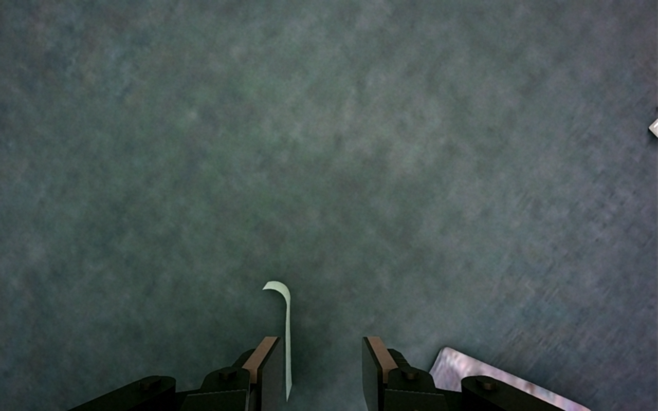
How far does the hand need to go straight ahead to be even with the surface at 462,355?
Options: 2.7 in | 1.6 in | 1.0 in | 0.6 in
2.7 in
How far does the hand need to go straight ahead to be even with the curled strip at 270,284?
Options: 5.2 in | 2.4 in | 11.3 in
2.4 in
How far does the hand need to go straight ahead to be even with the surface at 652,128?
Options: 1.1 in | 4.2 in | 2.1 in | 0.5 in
2.1 in
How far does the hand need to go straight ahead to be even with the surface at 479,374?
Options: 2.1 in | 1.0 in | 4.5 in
2.1 in
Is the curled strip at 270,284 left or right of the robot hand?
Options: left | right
left
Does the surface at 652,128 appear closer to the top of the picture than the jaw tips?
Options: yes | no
yes
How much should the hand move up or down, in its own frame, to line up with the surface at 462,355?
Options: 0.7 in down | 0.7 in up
0.7 in down
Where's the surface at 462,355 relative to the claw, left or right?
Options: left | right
right
